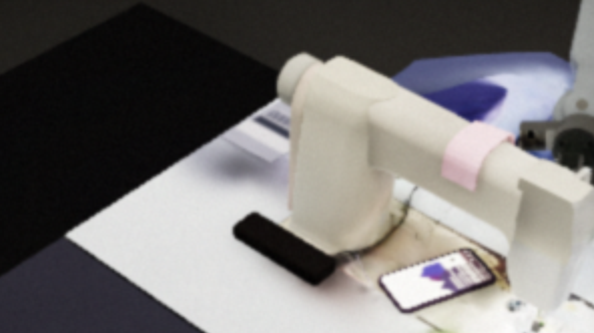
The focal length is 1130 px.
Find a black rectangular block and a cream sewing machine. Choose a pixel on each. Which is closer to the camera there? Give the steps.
Black rectangular block: pixel (265, 243), depth ≈ 165.6 cm
Cream sewing machine: pixel (534, 195), depth ≈ 140.5 cm
Compare the depths: 140.5 < 165.6
Closer: cream sewing machine
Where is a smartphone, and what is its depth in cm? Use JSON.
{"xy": [410, 293], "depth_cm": 160.0}
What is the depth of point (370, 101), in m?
1.540
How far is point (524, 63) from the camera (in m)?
1.999
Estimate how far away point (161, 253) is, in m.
1.675
